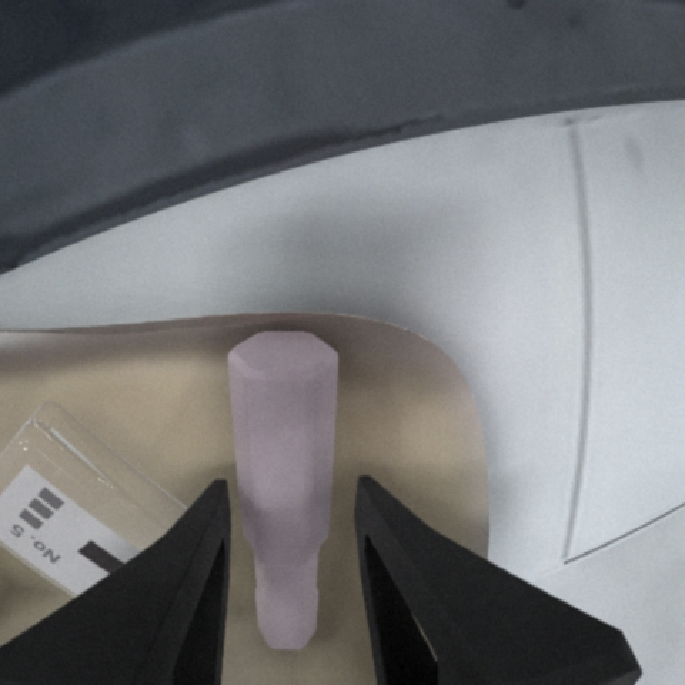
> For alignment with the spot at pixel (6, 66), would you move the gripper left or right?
Left
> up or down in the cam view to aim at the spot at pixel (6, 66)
Up
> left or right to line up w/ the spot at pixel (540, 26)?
Right
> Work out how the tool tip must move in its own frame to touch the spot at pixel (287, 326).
Left 1 mm / up 42 mm / forward 9 mm
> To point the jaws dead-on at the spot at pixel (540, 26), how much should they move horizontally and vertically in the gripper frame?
Right 57 mm / up 114 mm
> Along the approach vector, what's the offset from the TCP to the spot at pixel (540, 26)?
15 mm
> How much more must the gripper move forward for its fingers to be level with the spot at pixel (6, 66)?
13 mm
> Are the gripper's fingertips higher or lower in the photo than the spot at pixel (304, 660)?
Higher
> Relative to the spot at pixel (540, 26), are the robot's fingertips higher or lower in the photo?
Lower
